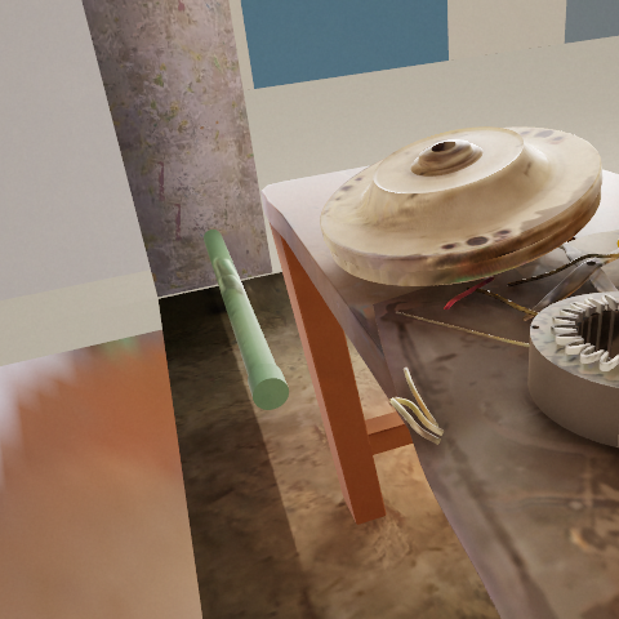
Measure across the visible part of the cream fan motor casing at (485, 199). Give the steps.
Real size ≈ 19.0 cm
Endpoints: (323, 240), (601, 170)
Apparent size = √((601 - 323)² + (240 - 170)²) = 287 px
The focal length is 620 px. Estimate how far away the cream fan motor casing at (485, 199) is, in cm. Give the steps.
Distance = focal length · real size / apparent size = 620 · 19.0 / 287 = 41.0 cm
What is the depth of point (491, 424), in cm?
28.2
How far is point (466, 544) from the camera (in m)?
0.22
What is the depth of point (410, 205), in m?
0.41
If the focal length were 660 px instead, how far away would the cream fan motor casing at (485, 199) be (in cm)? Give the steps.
Distance = focal length · real size / apparent size = 660 · 19.0 / 287 = 43.7 cm
